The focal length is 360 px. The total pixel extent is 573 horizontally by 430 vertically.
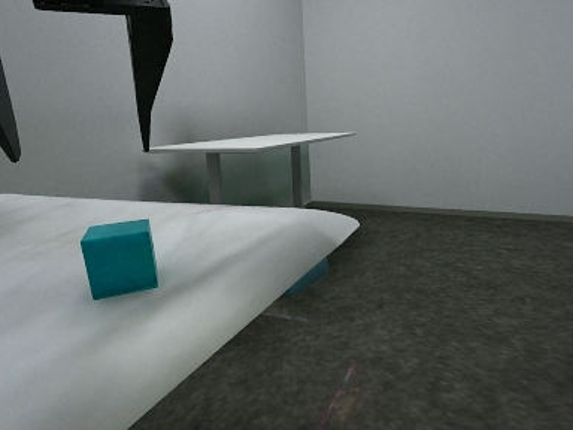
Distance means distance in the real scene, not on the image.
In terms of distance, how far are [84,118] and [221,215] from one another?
141.8cm

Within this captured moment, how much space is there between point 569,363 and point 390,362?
1.972ft

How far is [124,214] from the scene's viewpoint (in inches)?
19.61

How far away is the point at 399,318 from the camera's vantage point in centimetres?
148.6

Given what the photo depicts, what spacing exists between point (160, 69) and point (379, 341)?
134.4 centimetres

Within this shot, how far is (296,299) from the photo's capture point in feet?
5.68

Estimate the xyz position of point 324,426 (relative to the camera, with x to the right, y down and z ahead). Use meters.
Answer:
(0.110, 0.594, 1.000)

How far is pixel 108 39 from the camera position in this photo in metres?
1.65

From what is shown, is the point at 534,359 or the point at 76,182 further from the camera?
the point at 76,182

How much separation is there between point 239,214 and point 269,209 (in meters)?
0.04

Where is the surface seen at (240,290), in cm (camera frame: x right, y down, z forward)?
(-3.2, 5.5, 26.5)

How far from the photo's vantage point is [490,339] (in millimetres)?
1290

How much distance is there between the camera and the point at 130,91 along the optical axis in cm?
176.3

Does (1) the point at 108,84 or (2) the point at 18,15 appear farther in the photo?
(1) the point at 108,84

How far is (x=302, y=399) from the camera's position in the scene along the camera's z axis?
43.58 inches

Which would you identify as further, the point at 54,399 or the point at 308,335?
the point at 308,335

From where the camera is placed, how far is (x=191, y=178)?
7.030 feet
